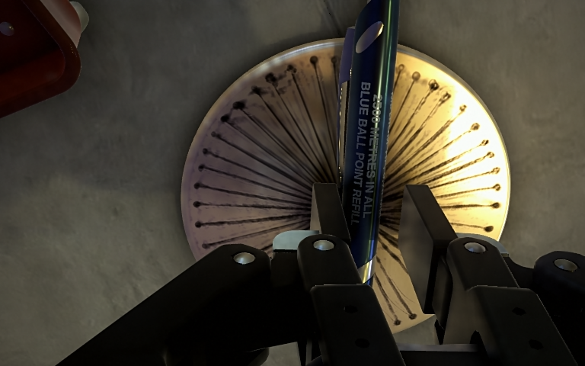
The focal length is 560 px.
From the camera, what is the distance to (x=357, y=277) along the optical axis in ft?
0.379

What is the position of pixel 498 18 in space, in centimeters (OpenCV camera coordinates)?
(6.0, -4.8, 16.4)

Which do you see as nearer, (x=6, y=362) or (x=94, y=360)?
(x=94, y=360)

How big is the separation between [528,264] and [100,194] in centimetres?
14.7

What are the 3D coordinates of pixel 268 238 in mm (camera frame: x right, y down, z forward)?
(-8, 18, 181)

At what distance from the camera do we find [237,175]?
0.173 meters

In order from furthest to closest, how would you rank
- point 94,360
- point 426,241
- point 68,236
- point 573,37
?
1. point 68,236
2. point 573,37
3. point 426,241
4. point 94,360

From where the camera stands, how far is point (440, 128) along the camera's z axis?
6.62 inches

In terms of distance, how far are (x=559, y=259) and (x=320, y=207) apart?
6.0cm

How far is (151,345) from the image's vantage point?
0.095 m

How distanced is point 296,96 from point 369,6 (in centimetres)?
3.3

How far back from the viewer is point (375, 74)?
0.493ft

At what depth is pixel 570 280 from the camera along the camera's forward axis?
4.64 inches

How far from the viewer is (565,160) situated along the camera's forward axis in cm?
18.2

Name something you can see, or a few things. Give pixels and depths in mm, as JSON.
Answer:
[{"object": "blue pen", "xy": [361, 192], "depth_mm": 164}]

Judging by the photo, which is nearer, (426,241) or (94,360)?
(94,360)

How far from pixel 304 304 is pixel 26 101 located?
0.258 ft

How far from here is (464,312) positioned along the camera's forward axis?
0.113 m
